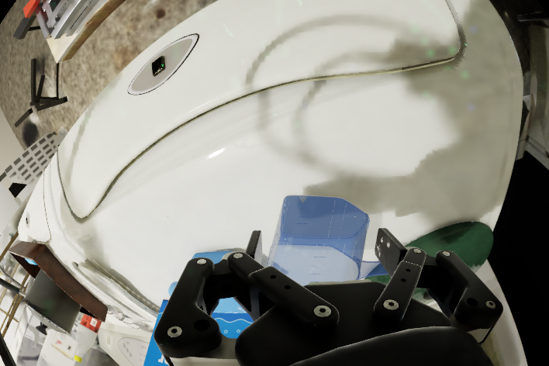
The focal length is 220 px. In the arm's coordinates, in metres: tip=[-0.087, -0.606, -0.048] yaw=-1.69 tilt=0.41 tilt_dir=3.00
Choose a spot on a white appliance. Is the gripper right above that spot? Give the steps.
White appliance: pixel (305, 25)
Spot straight below the gripper: (315, 205)
Error right in the image: about -0.010 m
Error up in the image: about 0.144 m
Image right, in the arm's axes = (cos(yaw), sin(yaw)) = (cos(-1.69), sin(-1.69)) = (-0.119, -0.993)
Image up, in the arm's axes = (-sin(yaw), cos(yaw)) = (0.993, -0.119)
Move = error right * image right + error up * image up = -0.010 * (-0.119, -0.993) + 0.144 * (0.993, -0.119) = (0.144, -0.007) m
Target = tip + move = (-0.087, -0.606) + (0.144, -0.007) = (0.057, -0.613) m
Distance to move = sqrt(0.144^2 + (-0.007)^2) = 0.144 m
Lined up (within 0.02 m)? 0.144 >= 0.02, so no
